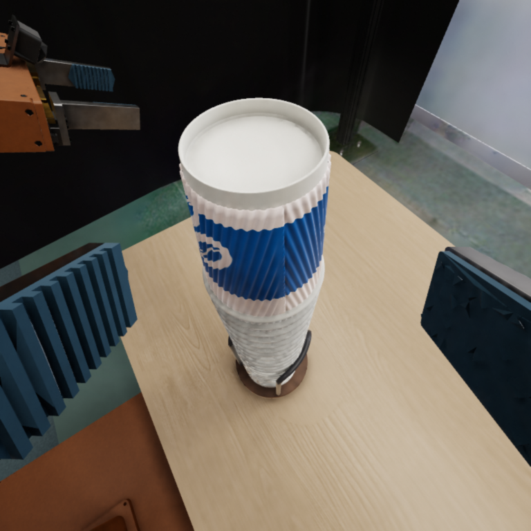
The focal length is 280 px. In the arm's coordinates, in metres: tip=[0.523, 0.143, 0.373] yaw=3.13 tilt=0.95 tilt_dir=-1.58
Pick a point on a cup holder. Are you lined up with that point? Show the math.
Cup holder: at (258, 390)
Spot straight below the gripper: (275, 403)
Error right in the picture ≈ -0.025 m
Error up in the picture ≈ 0.015 m
Picture right, in the arm's axes = (cos(yaw), sin(yaw)) = (cos(3.13), sin(3.13)) = (-1.000, 0.012)
Picture up, in the arm's axes = (-sin(yaw), cos(yaw)) = (-0.012, -1.000)
Move = error right × picture right + error up × picture up = -0.025 × (-1.000, 0.012) + 0.015 × (-0.012, -1.000) = (0.025, -0.015) m
Goal = tip + move = (0.523, 0.143) + (0.025, -0.015) = (0.548, 0.128) m
Distance to move = √(0.025² + (-0.015)²) = 0.029 m
Lined up (within 0.02 m)? 0.029 ≥ 0.02, so no
